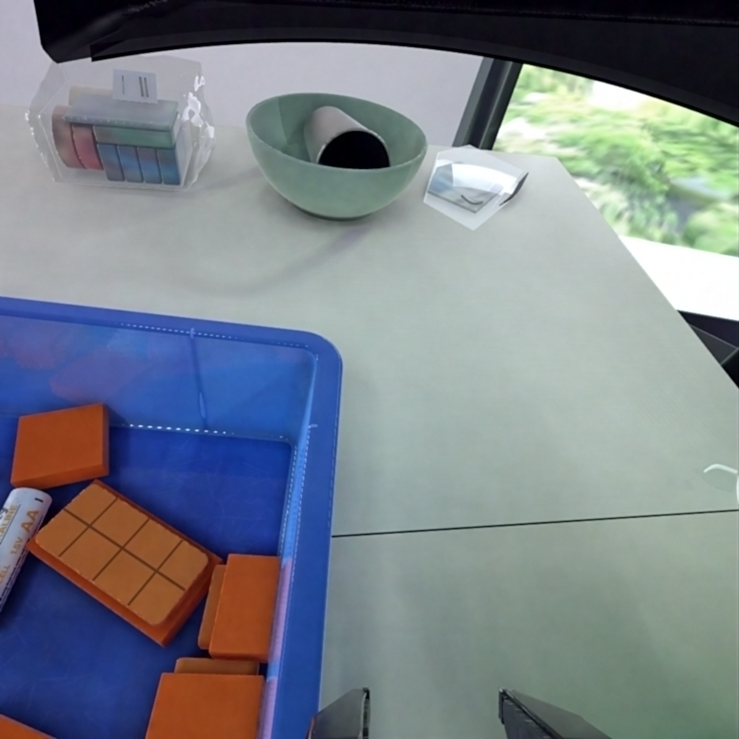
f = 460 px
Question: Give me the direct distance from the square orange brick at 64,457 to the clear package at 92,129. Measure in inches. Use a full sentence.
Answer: In the real scene, the square orange brick at 64,457 and the clear package at 92,129 are separated by 10.0 in, point to point.

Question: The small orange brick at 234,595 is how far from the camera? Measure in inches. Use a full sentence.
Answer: The small orange brick at 234,595 lies at roughly 6.4 in from the camera.

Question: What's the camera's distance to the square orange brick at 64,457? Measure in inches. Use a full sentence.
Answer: The picture puts the square orange brick at 64,457 at a depth of 7.4 in.

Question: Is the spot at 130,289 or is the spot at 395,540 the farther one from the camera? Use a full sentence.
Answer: Out of the spot at 130,289 and the spot at 395,540, the one further from the camera is the spot at 130,289.

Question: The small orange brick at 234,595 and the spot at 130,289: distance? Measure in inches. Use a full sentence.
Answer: Going straight from the small orange brick at 234,595 to the spot at 130,289 covers 8.0 in.

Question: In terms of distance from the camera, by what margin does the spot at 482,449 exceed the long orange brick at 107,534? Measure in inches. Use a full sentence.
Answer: The difference in camera distance, the spot at 482,449 minus the long orange brick at 107,534, is 2.8 in.

